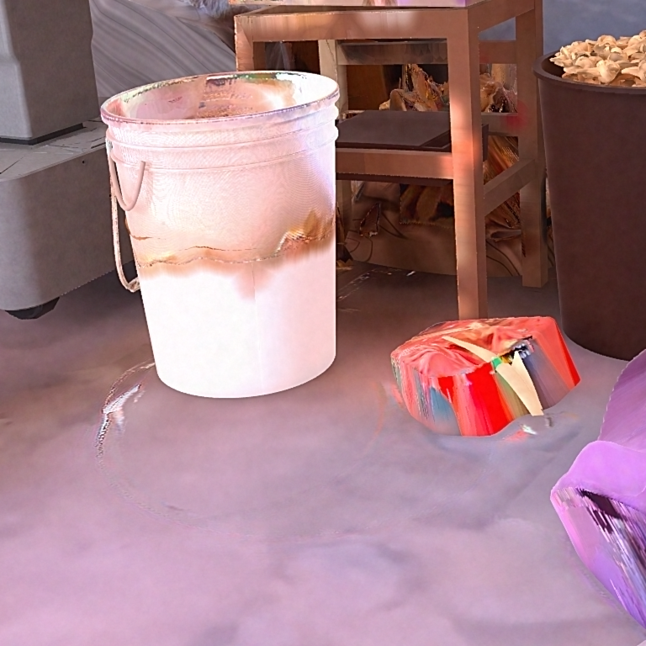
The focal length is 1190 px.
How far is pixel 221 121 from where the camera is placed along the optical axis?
4.406 feet

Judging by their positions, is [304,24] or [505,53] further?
[505,53]

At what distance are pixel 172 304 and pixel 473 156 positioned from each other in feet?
1.39

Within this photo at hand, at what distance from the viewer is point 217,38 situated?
2.19 m

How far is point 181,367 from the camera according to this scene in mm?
1513

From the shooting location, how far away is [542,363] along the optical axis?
1429mm

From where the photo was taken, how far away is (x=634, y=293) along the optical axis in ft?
4.83

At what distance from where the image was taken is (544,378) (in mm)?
1423

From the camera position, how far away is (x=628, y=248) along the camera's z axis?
144.9 centimetres

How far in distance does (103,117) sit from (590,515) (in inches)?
29.96

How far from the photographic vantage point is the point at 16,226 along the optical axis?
1.63m

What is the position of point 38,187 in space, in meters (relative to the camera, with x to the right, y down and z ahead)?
(-0.395, -0.189, 1.646)

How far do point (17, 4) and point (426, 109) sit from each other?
2.113 feet

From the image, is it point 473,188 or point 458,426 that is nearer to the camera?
point 458,426

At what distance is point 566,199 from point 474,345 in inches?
9.02

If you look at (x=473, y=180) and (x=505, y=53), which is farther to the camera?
(x=505, y=53)

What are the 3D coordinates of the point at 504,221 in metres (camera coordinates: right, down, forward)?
(0.279, -0.156, 1.823)
